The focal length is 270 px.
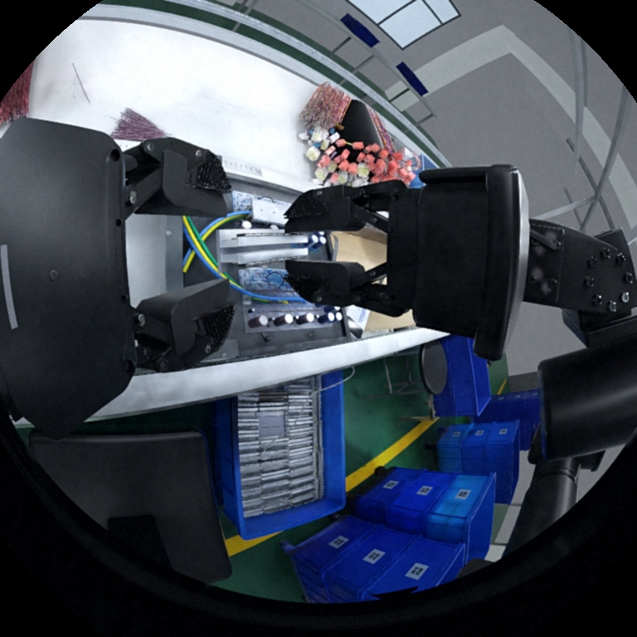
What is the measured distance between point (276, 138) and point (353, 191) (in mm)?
426

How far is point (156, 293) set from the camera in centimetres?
37.1

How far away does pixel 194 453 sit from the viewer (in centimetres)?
65.2

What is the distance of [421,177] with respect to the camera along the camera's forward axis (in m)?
0.060

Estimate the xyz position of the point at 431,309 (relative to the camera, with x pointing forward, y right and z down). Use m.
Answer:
(0.065, 0.030, -0.002)

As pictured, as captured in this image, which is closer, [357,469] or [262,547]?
[262,547]

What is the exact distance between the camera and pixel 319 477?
0.915 meters

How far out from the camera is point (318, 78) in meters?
0.725

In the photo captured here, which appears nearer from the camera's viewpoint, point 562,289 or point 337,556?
point 562,289

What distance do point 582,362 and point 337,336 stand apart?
14.75 inches

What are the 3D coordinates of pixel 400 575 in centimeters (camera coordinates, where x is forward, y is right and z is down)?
(60.6, 29.7, 93.2)

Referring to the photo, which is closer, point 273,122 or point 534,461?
point 534,461

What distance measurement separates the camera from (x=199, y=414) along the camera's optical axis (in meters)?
0.929

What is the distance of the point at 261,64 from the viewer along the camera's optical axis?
15.89 inches

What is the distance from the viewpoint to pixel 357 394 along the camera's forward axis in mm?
1529

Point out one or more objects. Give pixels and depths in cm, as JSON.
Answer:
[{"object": "heat sink", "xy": [249, 249], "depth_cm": 24.6}]

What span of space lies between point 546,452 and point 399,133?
1458 millimetres

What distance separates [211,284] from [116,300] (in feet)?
0.319
